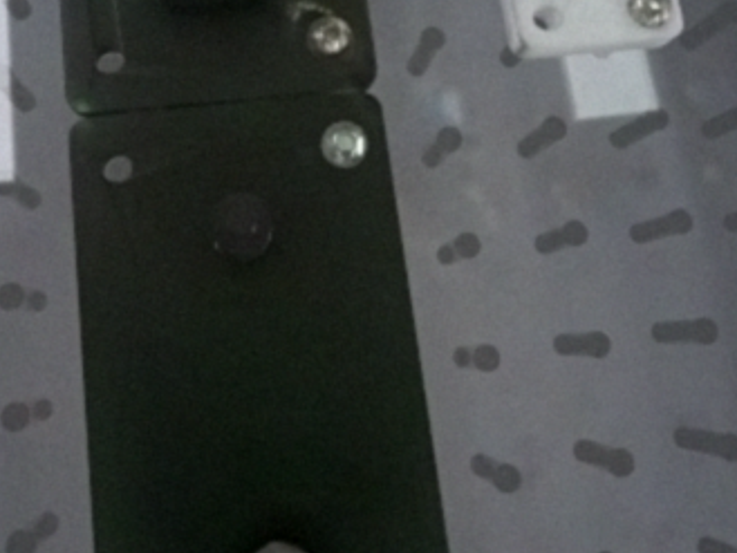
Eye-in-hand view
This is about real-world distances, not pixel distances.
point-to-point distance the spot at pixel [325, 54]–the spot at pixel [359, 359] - 2.7 inches
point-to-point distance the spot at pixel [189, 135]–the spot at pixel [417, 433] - 3.1 inches
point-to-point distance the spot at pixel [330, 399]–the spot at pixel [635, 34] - 4.3 inches
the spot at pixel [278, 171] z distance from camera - 5.2 inches
